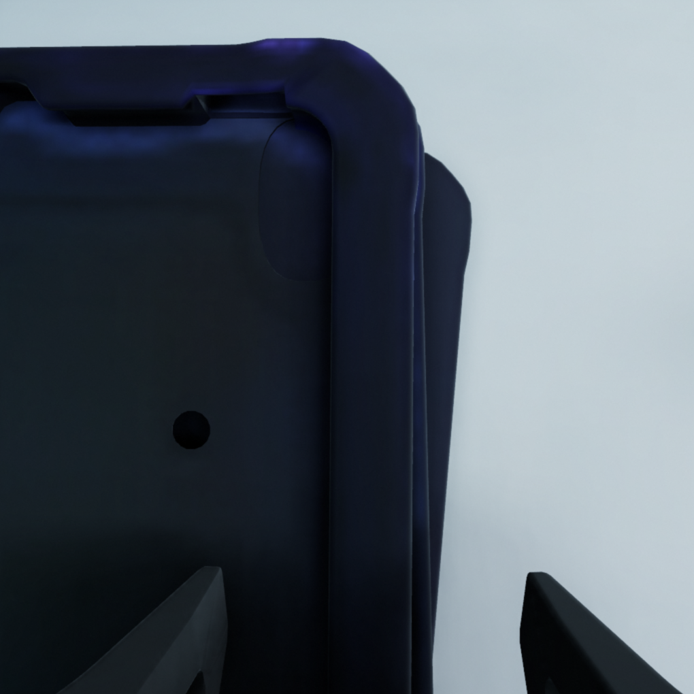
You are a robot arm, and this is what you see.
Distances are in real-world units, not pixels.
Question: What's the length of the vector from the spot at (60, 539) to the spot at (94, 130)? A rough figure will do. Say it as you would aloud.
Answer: eight centimetres

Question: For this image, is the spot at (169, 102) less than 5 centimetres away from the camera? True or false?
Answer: false

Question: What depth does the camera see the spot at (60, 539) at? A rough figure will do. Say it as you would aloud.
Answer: thirteen centimetres

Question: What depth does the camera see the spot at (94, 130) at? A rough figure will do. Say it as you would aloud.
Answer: thirteen centimetres

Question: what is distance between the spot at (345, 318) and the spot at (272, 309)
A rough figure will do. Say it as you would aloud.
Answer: two centimetres

